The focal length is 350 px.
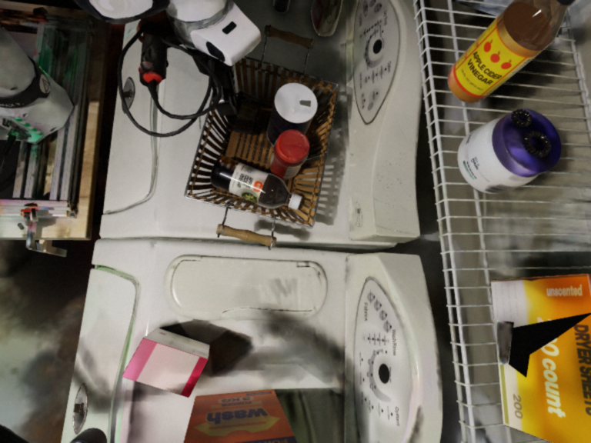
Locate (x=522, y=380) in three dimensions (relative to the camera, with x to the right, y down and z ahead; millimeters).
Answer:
(272, 190, 418)

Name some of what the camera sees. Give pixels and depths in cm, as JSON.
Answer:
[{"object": "black-capped bottle", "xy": [537, 30], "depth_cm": 40.9}, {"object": "slatted basket", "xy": [285, 35], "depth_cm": 72.3}, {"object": "white lid panel", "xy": [212, 291], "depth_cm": 70.7}, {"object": "washing machine", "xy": [95, 379], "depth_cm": 68.7}]

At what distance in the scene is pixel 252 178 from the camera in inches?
27.54

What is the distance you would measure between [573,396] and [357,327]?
1.299 ft

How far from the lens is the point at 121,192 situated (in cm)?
77.8

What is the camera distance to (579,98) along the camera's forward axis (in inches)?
25.61

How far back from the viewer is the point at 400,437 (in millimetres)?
607

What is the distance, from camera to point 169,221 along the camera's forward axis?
0.731 metres

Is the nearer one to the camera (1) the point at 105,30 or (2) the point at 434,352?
(2) the point at 434,352

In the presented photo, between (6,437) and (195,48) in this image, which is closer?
(6,437)

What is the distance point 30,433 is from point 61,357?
0.948 ft

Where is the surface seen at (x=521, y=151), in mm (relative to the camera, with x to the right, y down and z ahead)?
(287, -88, 444)

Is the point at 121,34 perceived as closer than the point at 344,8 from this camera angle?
No

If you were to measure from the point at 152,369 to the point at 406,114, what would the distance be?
69.5 centimetres

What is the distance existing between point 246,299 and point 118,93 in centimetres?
58.8

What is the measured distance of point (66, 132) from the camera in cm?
83.6

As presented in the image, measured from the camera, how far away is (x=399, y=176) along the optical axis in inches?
30.37

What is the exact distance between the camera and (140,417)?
2.128ft
